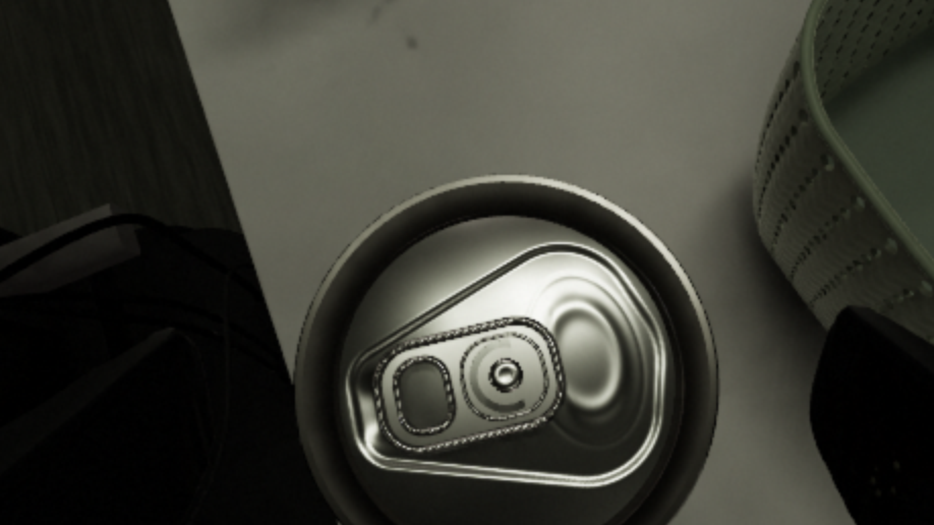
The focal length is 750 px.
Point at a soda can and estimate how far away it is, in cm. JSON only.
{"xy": [485, 316], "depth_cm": 9.9}
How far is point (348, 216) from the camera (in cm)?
25.4
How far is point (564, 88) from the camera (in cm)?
26.4
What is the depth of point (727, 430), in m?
0.235
